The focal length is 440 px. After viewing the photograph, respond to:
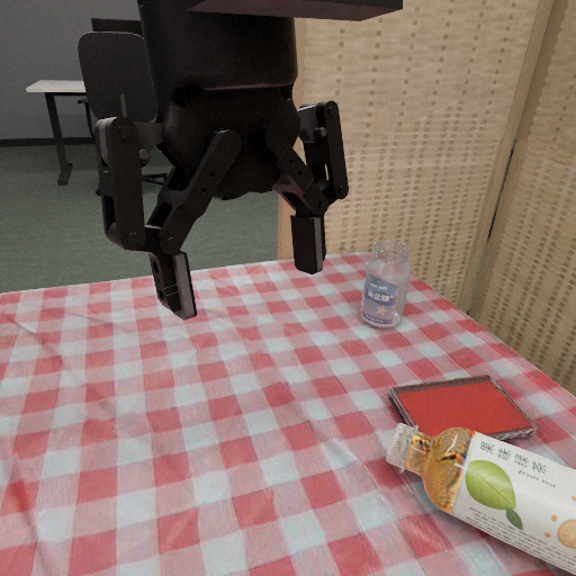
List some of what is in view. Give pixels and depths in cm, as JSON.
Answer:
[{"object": "clear bottle", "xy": [379, 303], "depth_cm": 58.5}, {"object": "orange juice drink bottle", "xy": [540, 495], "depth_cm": 31.5}]

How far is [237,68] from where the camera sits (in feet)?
0.642

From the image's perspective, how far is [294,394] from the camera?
1.587ft

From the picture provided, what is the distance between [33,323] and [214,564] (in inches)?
16.52

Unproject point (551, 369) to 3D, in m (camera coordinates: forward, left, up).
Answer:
(0.851, -0.507, -0.157)

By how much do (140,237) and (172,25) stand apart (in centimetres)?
9.4

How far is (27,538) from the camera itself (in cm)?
33.4

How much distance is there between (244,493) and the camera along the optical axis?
377mm

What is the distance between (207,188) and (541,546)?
336 millimetres

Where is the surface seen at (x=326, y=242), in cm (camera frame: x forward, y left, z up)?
(83.1, -7.3, 8.5)

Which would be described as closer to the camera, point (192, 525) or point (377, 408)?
point (192, 525)

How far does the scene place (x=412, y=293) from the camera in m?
0.698

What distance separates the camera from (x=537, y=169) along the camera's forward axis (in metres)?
0.838

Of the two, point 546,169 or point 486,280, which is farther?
point 486,280

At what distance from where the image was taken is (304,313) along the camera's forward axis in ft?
2.094

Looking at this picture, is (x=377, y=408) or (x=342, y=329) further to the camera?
(x=342, y=329)

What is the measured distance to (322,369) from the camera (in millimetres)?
526

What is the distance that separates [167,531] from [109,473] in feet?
0.269
